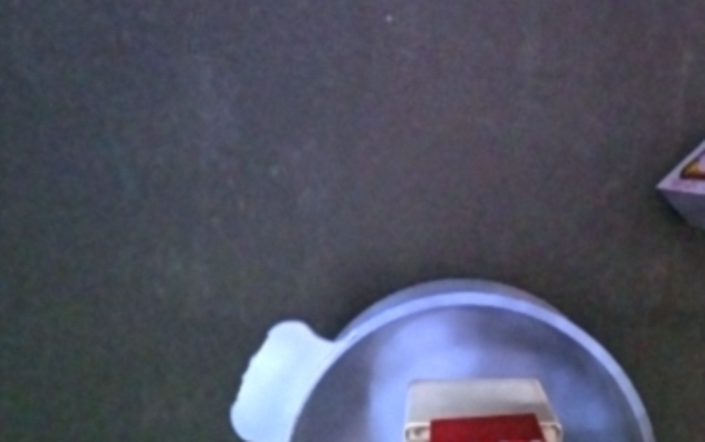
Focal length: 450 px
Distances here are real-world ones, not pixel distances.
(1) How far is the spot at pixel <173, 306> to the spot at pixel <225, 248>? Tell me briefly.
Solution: I'd say 33 mm.
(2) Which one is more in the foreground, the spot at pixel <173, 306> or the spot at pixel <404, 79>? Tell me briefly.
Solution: The spot at pixel <404, 79> sits closer.
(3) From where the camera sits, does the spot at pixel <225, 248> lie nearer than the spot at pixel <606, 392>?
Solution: no
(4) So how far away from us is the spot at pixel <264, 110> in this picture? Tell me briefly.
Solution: It's roughly 192 mm from the lens.
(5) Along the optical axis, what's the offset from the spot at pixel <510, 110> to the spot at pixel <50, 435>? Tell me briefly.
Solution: Estimated 51 mm.
